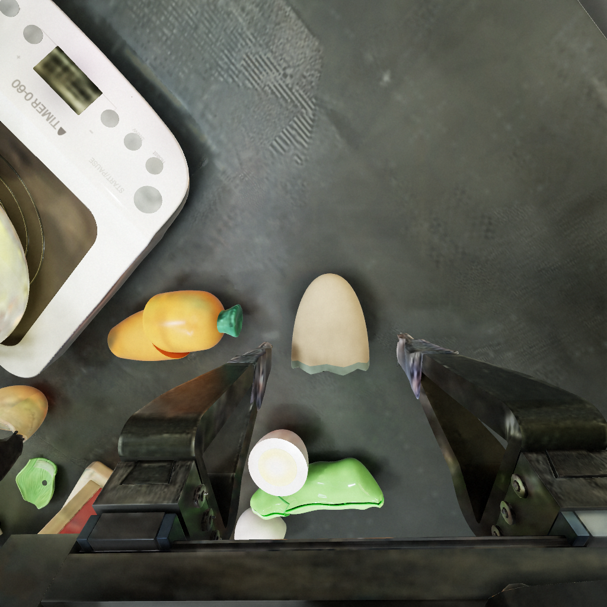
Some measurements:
Where along the depth axis is the orange toy carrot seen at (164, 321), counting from the camera? Measure in mm.
=> 162
So how far away from us is the green leaf seen at (32, 483) in this picture? Measure in mm.
=> 268
How far off is the green leaf seen at (32, 483) from pixel (318, 146)? Measure in mm.
=> 370
Quick sanity check: pixel (35, 172) more than 300 millimeters out from the camera? True or false?
=> false
